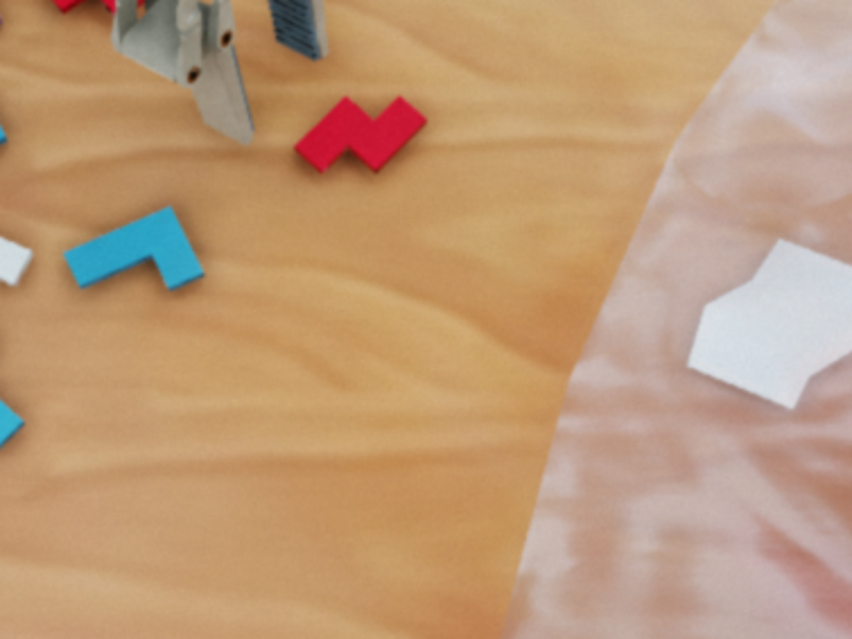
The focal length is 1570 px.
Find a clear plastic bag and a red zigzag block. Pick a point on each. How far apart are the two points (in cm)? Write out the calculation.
Clear plastic bag: pixel (830, 174), depth ≈ 63.0 cm
Red zigzag block: pixel (355, 132), depth ≈ 61.9 cm
Offset across the image ≈ 19.0 cm
Depth offset = 63.0 - 61.9 = 1.1 cm
Straight-line distance = sqrt(offset across the image^2 + depth offset^2) = sqrt(19.0^2 + 1.1^2) = 19.0 cm
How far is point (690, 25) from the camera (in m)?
0.645
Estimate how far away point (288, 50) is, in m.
0.627
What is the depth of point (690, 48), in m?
0.644
